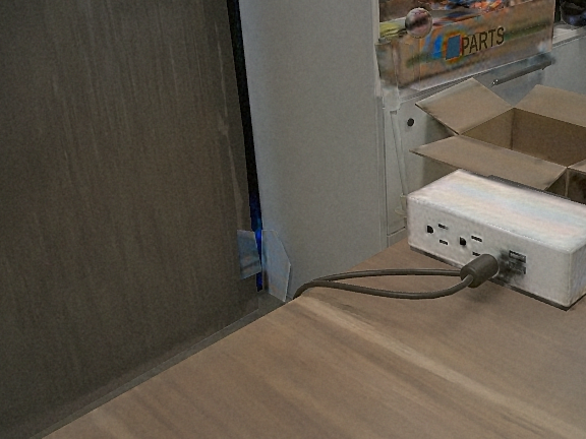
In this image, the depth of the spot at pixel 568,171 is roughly 1.3 m.
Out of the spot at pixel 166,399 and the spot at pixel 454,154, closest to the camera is the spot at pixel 166,399.
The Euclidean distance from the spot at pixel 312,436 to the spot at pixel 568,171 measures 0.9 m.
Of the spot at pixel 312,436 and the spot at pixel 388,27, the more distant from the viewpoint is the spot at pixel 388,27.
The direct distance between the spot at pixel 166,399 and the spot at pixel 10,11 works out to 1.2 m.
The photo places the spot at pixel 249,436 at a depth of 0.4 m.
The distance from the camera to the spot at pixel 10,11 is 1.5 m.
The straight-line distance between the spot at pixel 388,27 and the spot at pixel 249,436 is 1.3 m.
